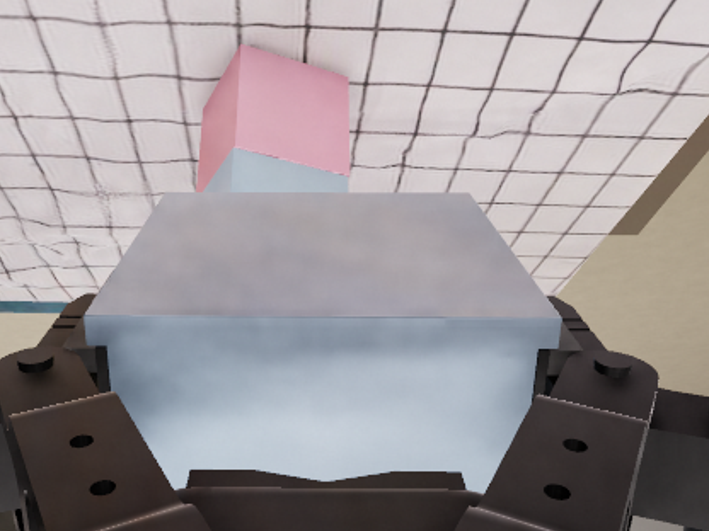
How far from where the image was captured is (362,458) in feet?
0.41

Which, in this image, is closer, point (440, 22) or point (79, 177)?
point (440, 22)

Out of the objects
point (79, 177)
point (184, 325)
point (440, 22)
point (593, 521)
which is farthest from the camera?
point (79, 177)

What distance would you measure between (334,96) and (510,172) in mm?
178

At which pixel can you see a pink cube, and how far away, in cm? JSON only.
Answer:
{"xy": [265, 96], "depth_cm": 44.5}

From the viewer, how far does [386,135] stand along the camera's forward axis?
0.54 m

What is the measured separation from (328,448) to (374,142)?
0.44 metres

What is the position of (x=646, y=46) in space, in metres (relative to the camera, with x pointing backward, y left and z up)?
(-0.467, -0.168, 0.126)

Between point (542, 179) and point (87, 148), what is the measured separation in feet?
1.10

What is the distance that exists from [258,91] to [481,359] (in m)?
0.35

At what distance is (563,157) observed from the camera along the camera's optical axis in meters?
0.57

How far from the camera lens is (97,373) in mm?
115

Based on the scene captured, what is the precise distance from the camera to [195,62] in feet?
1.53

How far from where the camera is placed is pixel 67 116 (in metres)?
0.51

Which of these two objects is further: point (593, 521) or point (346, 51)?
point (346, 51)

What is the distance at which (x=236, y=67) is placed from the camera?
0.45 meters

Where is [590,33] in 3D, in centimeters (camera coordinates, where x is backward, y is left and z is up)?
(-45.4, -13.2, 13.1)

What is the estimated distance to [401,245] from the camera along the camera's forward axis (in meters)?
0.15
